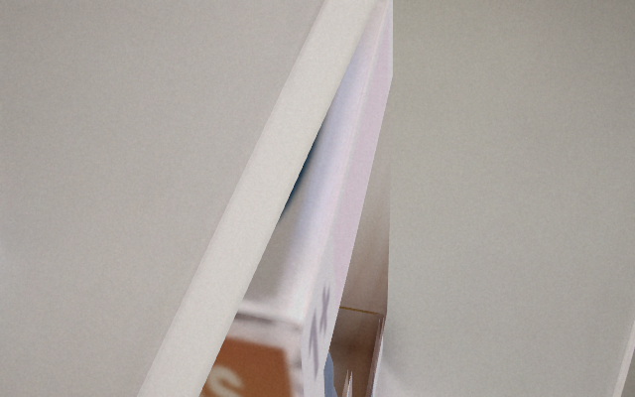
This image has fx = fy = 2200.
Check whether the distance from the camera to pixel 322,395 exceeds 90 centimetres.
No
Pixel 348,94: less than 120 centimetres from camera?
Yes
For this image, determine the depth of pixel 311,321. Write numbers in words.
Forty-seven centimetres
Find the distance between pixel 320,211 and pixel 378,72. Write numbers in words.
Six centimetres
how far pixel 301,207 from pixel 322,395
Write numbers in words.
Five centimetres
